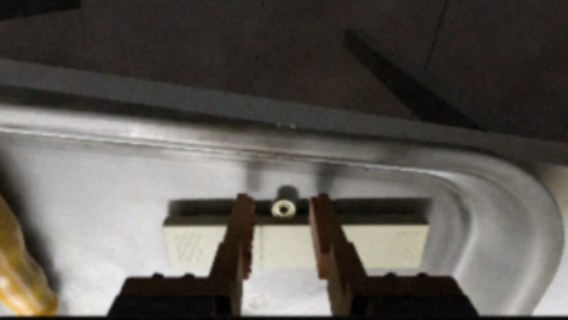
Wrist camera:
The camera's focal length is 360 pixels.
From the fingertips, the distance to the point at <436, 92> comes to 0.316 m.
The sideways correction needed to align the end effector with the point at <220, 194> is 0.027 m left.
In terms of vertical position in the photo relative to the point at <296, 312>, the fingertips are further up.
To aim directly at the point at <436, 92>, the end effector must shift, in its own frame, down.
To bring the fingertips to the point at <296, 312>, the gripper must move 0.009 m right, 0.072 m down and 0.009 m forward.
